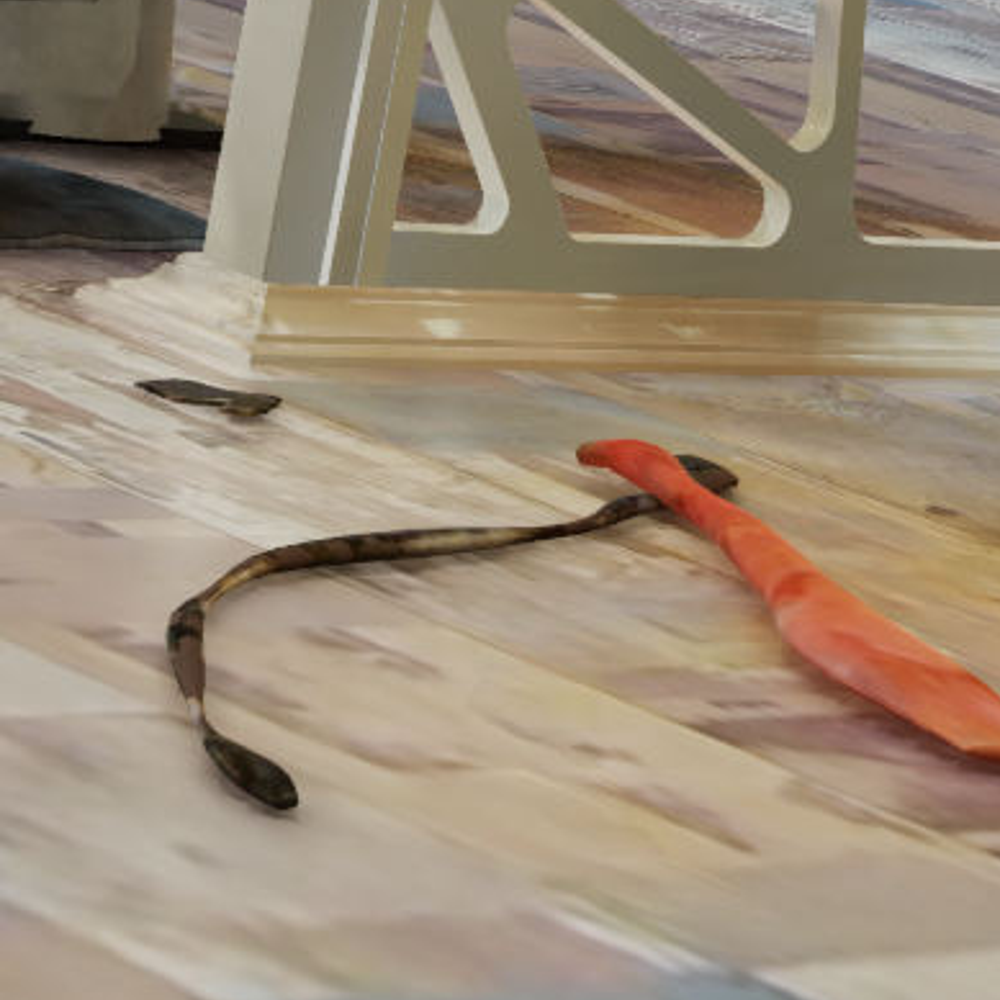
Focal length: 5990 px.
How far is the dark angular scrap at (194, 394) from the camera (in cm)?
211.2
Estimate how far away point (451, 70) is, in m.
2.312
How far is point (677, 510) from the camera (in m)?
2.074
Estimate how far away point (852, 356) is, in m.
2.461
